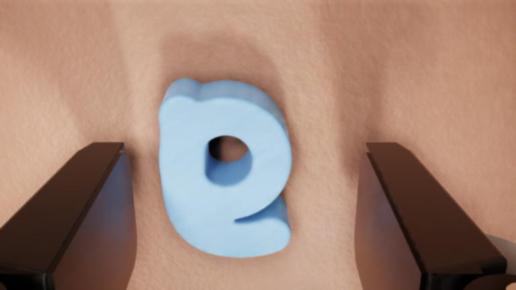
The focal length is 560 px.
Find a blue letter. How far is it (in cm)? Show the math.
Location: (236, 202)
Opposite edges: (225, 80), (225, 256)
Span in the image = 256 - 80 = 176 px
Physical span ≈ 3.2 cm
Depth = focal length * physical span / span in the image = 560 * 3.2 / 176 = 10.2 cm
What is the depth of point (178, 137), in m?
0.09
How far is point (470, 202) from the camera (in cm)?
11.2
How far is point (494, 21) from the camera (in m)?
0.10
